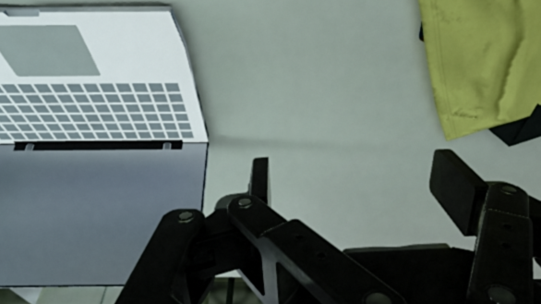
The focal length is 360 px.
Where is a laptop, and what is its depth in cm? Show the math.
Position in the image: (50, 94)
Edge pixels: (71, 7), (73, 287)
Span in pixels = √((73 - 71)² + (287 - 7)²) = 280 px
Real span ≈ 40.2 cm
Distance = focal length × real span / span in pixels = 360 × 40.2 / 280 = 51.7 cm
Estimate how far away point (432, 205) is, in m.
0.834
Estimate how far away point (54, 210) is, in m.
0.590
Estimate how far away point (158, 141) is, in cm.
63.8
